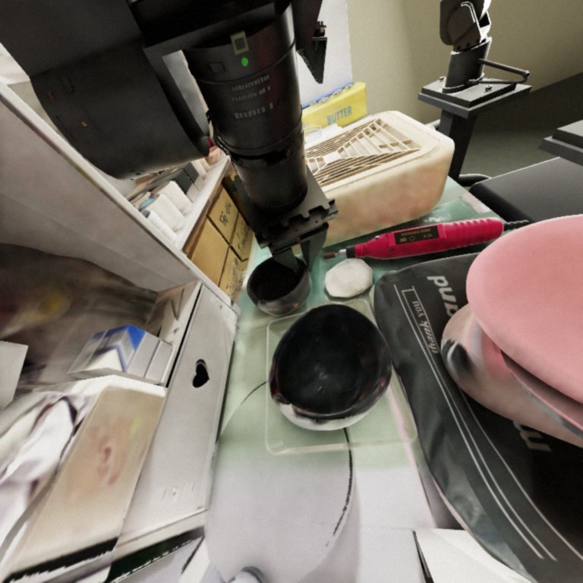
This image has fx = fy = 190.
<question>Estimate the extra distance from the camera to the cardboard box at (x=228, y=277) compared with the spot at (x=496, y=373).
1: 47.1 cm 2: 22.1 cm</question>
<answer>2</answer>
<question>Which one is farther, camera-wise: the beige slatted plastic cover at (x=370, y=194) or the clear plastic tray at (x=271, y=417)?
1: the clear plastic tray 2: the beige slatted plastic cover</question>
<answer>2</answer>
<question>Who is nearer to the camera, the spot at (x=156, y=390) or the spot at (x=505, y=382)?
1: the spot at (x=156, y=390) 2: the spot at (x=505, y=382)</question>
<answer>2</answer>
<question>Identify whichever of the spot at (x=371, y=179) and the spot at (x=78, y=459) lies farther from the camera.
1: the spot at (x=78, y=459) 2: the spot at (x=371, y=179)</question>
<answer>2</answer>
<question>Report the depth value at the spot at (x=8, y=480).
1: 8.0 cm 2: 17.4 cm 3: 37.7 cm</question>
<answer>1</answer>
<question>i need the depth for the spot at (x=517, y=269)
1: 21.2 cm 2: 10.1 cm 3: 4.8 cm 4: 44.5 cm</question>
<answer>2</answer>
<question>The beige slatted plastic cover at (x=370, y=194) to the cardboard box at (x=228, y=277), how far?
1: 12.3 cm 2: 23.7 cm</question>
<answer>2</answer>
